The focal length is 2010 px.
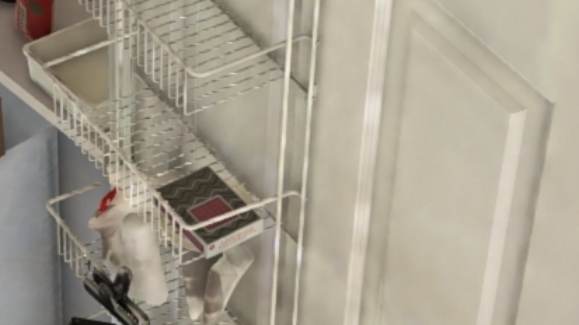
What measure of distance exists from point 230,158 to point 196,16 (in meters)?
0.150

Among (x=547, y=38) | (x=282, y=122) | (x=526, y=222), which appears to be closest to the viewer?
(x=547, y=38)

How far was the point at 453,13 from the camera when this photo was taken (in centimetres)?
158.3

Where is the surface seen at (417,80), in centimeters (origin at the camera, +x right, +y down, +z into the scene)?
(10.6, -6.8, 167.0)

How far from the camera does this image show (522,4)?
1.500 meters

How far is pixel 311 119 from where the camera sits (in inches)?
72.62

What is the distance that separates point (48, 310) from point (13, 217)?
25.6 cm

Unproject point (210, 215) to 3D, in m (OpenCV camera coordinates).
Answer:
(-0.075, 0.050, 1.919)

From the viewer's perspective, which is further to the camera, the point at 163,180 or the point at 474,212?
the point at 163,180

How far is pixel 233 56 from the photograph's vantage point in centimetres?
194.1

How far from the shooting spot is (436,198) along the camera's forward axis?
171.1 cm

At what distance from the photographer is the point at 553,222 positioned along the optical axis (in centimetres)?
156.9

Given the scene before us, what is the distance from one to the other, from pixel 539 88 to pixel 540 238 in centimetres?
13.7

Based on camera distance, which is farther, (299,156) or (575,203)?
(299,156)

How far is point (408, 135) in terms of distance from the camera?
1.714 m

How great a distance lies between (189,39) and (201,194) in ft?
0.577

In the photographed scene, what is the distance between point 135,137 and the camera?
220.7cm

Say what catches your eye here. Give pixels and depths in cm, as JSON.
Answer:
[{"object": "white door", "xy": [471, 49], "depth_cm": 159.5}]
